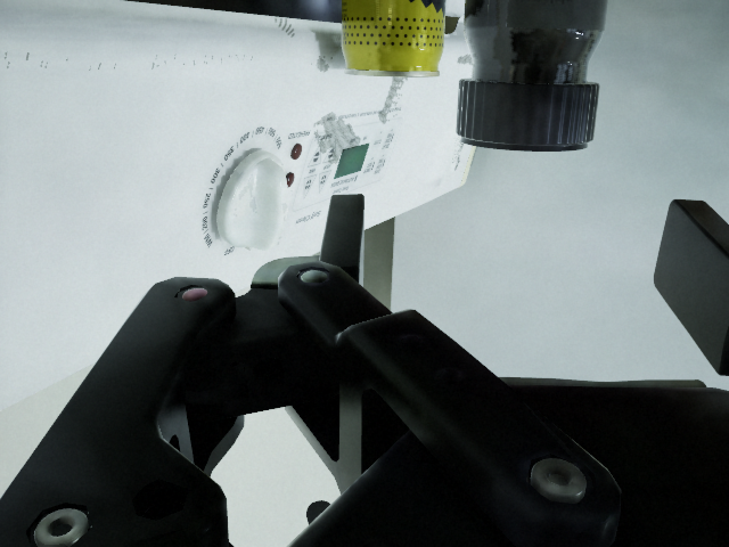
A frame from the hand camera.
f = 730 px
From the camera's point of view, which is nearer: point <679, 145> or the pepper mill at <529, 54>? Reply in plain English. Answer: Of point <679, 145> and the pepper mill at <529, 54>, nearest the camera position is the pepper mill at <529, 54>.
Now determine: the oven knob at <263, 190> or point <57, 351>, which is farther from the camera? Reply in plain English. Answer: Between point <57, 351> and the oven knob at <263, 190>, the one that lies farther from the camera is the oven knob at <263, 190>.
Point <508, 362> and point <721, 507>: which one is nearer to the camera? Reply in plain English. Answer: Comparing point <508, 362> with point <721, 507>, the nearer to the camera is point <721, 507>.
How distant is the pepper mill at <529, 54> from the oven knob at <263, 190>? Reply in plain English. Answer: The Euclidean distance from the oven knob at <263, 190> to the pepper mill at <529, 54> measures 20.7 centimetres.
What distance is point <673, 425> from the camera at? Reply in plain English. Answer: The estimated depth of point <673, 425> from the camera is 9.1 centimetres.
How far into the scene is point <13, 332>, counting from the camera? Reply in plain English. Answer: In this image, the depth of point <13, 332> is roughly 27.3 centimetres.
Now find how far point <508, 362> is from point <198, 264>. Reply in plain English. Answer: Point <198, 264> and point <508, 362> are 58.1 centimetres apart.
